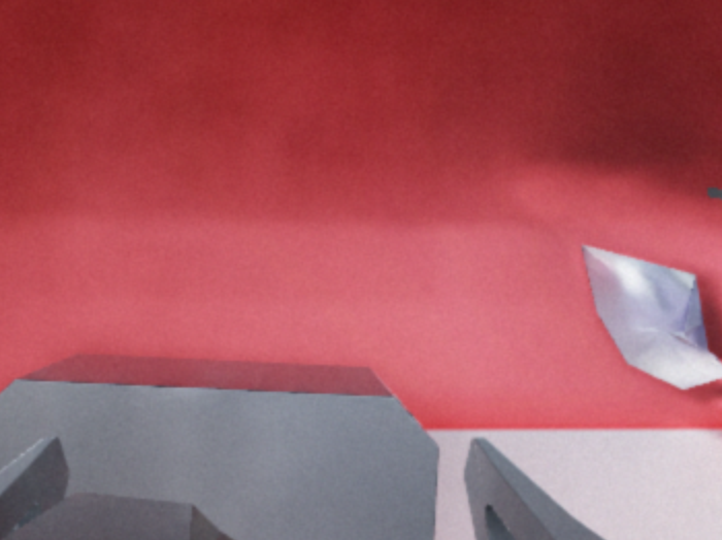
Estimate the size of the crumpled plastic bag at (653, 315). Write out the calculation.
True span ≈ 24.3 cm
Edges: (632, 258), (681, 389)
Apparent span = √((681 − 632)² + (389 − 258)²) = 140 px
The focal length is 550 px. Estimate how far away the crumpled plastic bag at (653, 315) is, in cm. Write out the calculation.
Distance from the camera = focal length × true span / apparent span = 550 × 24.3 / 140 = 95.5 cm
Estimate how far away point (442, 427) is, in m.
0.943
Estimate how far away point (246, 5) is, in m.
0.929
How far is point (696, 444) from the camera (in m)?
0.946
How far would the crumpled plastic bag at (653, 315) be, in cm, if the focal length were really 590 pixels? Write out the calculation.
Distance from the camera = focal length × true span / apparent span = 590 × 24.3 / 140 = 102.4 cm
